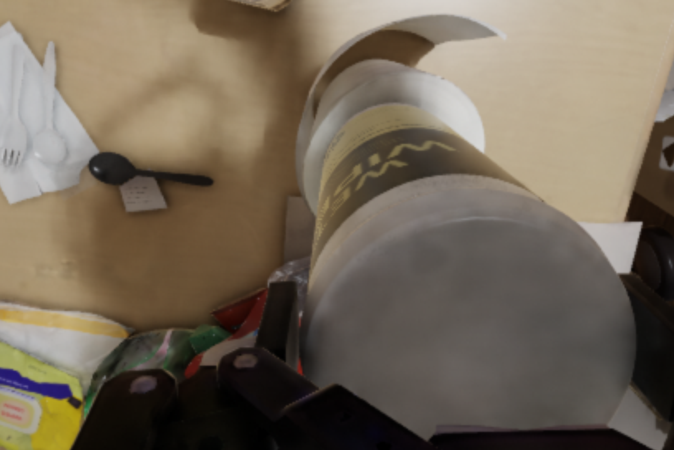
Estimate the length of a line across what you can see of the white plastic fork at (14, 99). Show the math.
Physical span ≈ 12.8 cm
Opposite edges: (14, 44), (14, 165)
Apparent span = 165 - 44 = 121 px
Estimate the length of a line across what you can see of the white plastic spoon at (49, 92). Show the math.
Physical span ≈ 13.0 cm
Opposite edges: (49, 43), (49, 165)
Apparent span = 165 - 43 = 122 px
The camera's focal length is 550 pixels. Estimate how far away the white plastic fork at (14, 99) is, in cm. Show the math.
Depth = focal length × physical span / apparent span = 550 × 12.8 / 121 = 58.2 cm
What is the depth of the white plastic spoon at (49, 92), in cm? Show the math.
Depth = focal length × physical span / apparent span = 550 × 13.0 / 122 = 58.6 cm
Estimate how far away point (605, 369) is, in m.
0.13
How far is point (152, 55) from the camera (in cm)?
58.1
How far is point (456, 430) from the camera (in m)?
0.09
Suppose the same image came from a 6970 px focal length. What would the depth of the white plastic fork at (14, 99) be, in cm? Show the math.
Depth = focal length × physical span / apparent span = 6970 × 12.8 / 121 = 737.3 cm
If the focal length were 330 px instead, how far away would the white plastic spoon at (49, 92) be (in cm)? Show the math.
Depth = focal length × physical span / apparent span = 330 × 13.0 / 122 = 35.2 cm
